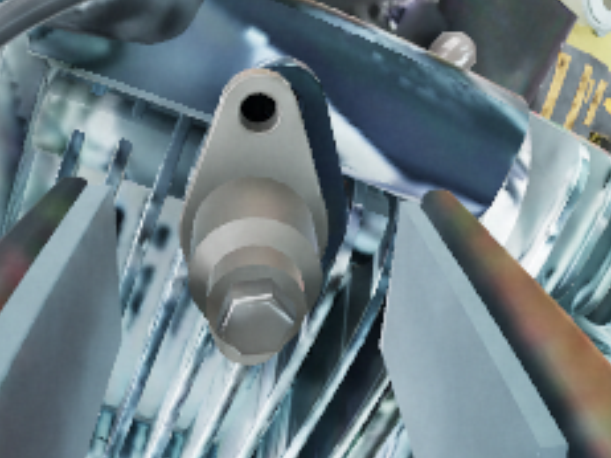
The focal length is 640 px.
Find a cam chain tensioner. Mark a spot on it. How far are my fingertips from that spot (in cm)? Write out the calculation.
Where the fingertips would meet: pixel (252, 271), depth ≈ 7.7 cm
Cam chain tensioner: pixel (271, 274), depth ≈ 6.7 cm
Forward = object depth - fingertip depth = 6.7 - 7.7 = -1.0 cm
Right of the fingertips ≈ 0.2 cm
Down from the fingertips ≈ 0.0 cm
Total distance = √(forward² + right² + down²) = √((-1.0)² + 0.2² + 0.0²) = 1.0 cm
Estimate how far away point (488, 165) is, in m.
0.100
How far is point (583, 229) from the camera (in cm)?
10.6
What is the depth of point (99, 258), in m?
0.066
